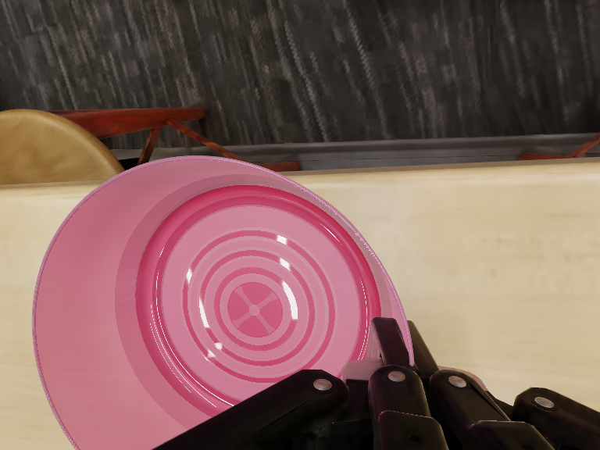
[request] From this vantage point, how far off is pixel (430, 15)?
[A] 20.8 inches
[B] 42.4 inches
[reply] [B]
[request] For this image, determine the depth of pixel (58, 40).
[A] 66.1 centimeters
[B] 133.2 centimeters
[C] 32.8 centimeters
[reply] [B]
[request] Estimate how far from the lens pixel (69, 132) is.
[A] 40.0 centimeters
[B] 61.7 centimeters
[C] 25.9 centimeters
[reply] [B]
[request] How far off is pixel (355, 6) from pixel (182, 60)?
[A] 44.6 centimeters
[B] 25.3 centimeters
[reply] [A]
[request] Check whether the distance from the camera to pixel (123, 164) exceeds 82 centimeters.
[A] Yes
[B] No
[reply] [A]
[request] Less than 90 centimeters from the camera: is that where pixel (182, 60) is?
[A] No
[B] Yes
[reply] [A]
